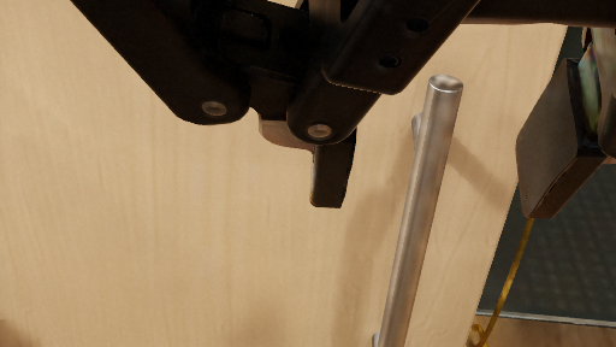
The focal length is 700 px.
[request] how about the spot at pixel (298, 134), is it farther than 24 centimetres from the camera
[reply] No.
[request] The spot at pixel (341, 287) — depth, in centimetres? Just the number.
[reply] 33.0
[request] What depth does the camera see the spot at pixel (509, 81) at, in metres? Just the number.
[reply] 0.260
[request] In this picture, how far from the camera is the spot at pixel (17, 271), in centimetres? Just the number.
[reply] 33.8
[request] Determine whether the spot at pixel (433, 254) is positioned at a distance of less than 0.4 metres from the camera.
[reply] Yes.
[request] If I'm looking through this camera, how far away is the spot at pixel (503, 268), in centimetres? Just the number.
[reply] 108.1
